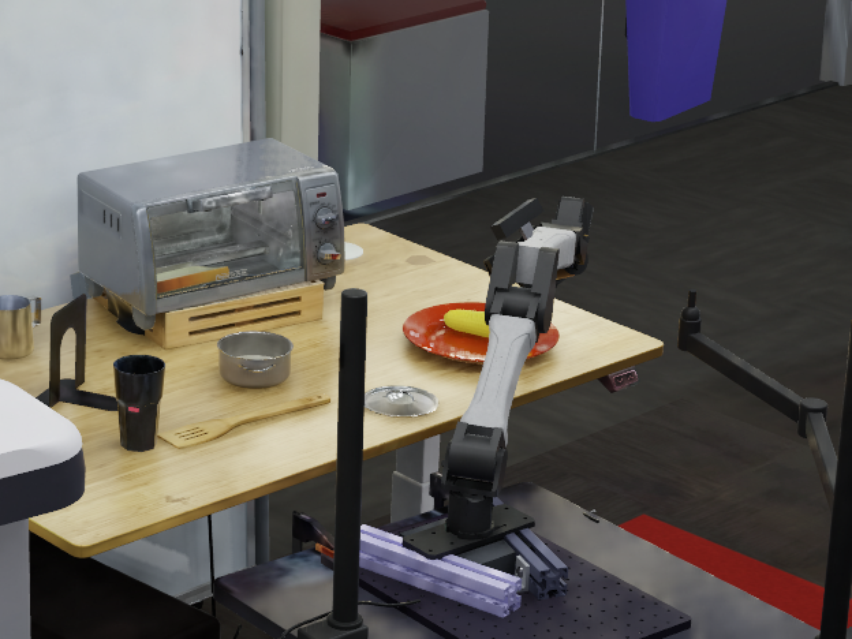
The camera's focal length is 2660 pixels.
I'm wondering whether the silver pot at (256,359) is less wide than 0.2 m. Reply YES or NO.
YES
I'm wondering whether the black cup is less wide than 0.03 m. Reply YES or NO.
NO
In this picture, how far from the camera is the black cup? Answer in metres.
3.9
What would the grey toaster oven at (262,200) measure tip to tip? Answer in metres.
0.4
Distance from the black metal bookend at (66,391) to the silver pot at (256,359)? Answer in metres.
0.3
